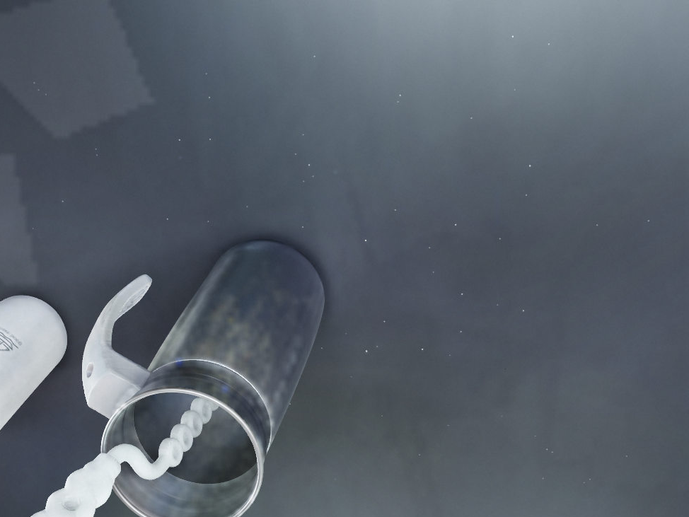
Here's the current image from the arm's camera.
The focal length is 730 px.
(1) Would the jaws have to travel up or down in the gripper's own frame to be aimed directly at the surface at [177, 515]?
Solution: In the gripper's frame, pointing straight at the surface at [177, 515] requires the gripper to move down.
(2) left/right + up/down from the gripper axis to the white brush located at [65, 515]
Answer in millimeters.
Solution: Move the gripper 117 millimeters to the left and 178 millimeters down.
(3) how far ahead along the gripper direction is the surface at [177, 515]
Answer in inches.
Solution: Around 7.5 inches forward.
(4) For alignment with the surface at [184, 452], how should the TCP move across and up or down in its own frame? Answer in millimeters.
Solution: The alignment correction needed for the surface at [184, 452] in gripper coordinates is 83 millimeters to the left and 231 millimeters down.
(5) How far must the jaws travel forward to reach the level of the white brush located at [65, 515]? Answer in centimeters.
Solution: It's 15.3 centimeters.
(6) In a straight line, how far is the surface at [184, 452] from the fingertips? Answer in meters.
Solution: 0.347 meters from the fingertips.
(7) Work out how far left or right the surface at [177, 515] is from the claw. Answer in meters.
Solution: About 0.077 meters to the left.
